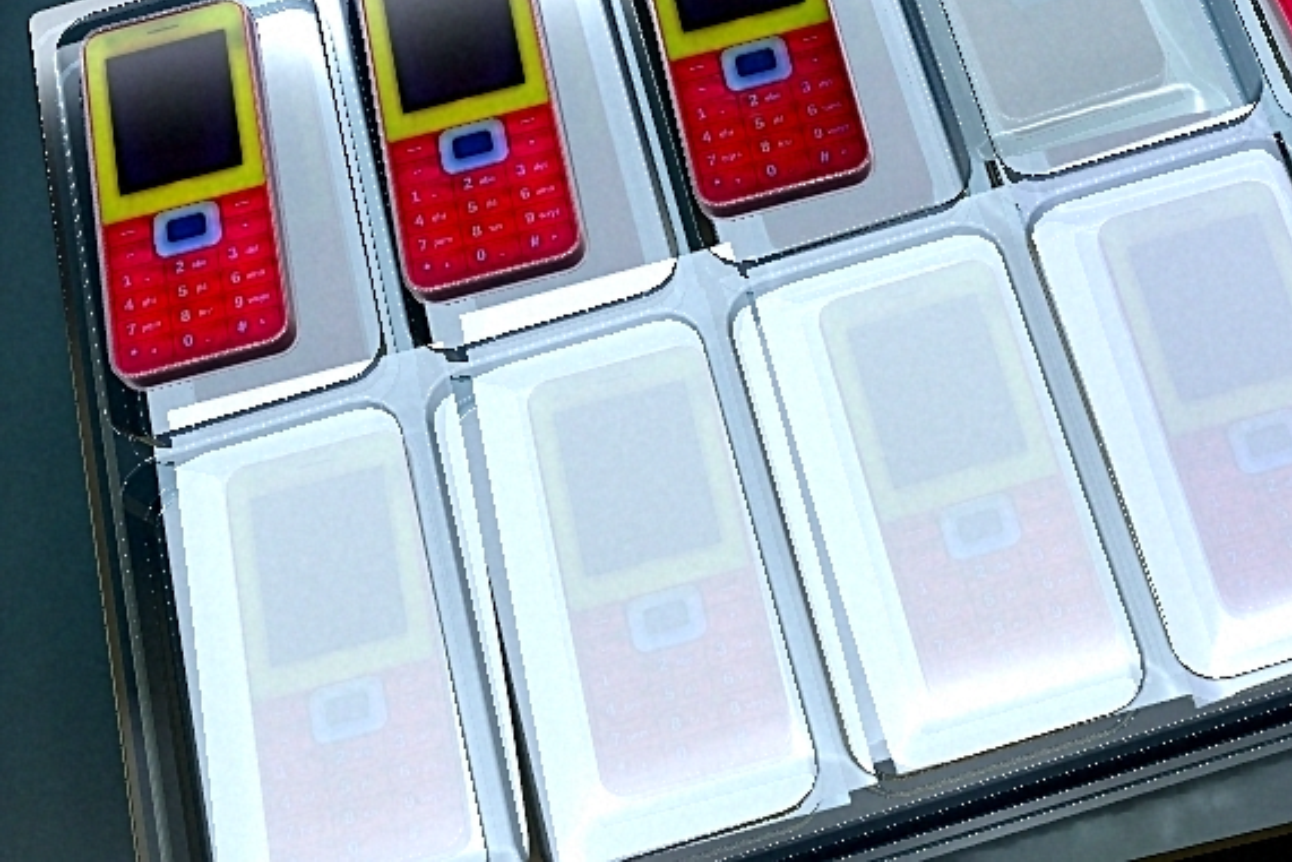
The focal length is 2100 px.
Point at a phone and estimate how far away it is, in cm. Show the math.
Location: (159, 148)
Edge pixels: (92, 206), (280, 180)
Span in the image = sqrt((280 - 92)^2 + (206 - 180)^2) = 190 px
Real span ≈ 5.6 cm
Depth = focal length * real span / span in the image = 2100 * 5.6 / 190 = 61.9 cm
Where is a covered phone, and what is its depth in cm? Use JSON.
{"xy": [1247, 419], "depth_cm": 56.6}
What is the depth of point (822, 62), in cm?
62.5
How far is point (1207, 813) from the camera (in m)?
0.560
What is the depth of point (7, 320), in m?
0.654
